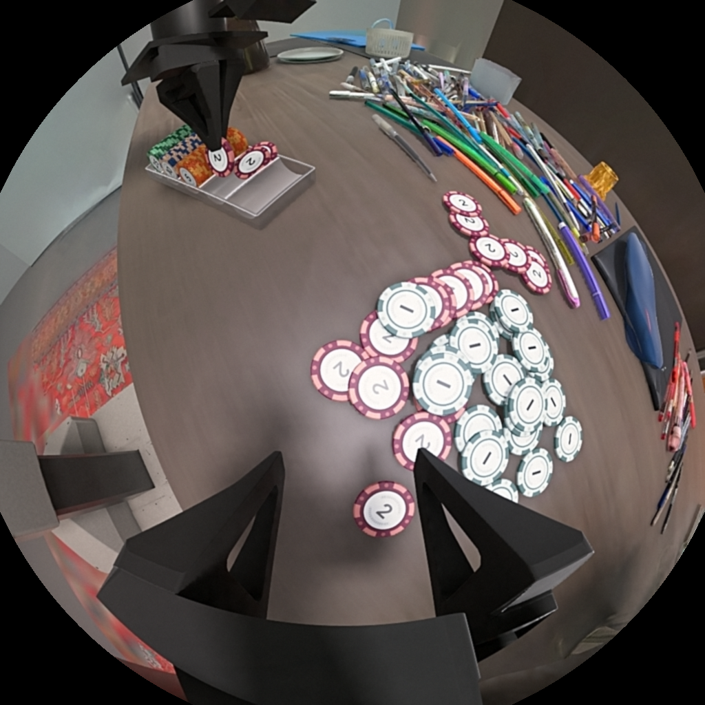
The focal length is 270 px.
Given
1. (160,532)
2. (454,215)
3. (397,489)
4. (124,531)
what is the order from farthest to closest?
(124,531) > (454,215) > (397,489) > (160,532)

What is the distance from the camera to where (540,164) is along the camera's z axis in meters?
0.245

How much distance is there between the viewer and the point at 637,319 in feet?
0.629

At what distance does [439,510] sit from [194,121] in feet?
0.964

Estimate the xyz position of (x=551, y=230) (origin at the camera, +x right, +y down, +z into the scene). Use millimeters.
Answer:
(229, -140, 223)

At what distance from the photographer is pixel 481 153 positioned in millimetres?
241

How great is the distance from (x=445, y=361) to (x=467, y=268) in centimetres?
8.2

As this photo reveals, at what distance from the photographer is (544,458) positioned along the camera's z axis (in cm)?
16.0

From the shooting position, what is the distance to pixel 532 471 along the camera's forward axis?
0.157 metres

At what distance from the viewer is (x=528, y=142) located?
0.876 ft

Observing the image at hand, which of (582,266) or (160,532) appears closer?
(160,532)

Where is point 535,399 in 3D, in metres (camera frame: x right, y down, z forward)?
(0.133, 0.034, 0.160)

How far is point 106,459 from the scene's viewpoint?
414 mm

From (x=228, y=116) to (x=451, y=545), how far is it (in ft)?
0.955

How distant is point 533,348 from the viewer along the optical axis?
6.95 inches

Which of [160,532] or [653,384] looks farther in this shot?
[653,384]

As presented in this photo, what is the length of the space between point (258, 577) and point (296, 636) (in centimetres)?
6.0
